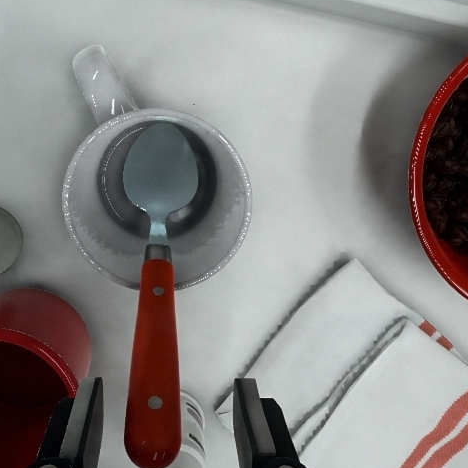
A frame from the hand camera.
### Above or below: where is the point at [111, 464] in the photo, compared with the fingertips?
below

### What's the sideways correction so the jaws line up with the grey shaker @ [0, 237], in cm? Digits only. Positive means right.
-9.5

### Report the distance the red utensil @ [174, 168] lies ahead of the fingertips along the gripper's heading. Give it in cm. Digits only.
13.2

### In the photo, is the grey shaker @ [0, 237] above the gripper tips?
yes

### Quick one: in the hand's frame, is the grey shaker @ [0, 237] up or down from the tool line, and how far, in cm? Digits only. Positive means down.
-1.7

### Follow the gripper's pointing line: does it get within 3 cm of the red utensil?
no

